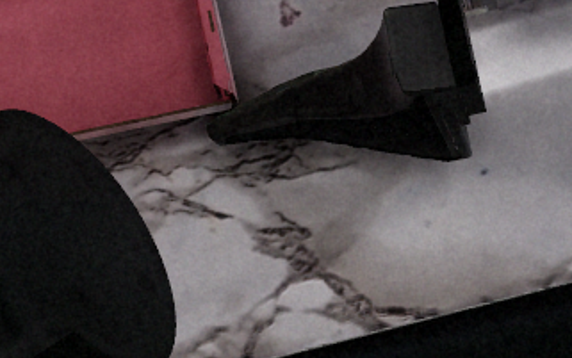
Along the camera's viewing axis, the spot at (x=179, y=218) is 19 inches out.
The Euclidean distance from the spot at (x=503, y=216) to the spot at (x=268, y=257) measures 3 inches.
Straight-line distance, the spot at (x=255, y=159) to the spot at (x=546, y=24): 4 inches.
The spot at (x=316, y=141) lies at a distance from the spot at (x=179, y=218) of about 2 inches.
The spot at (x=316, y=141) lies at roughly 19 inches from the camera.
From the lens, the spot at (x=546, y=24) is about 19 inches away.
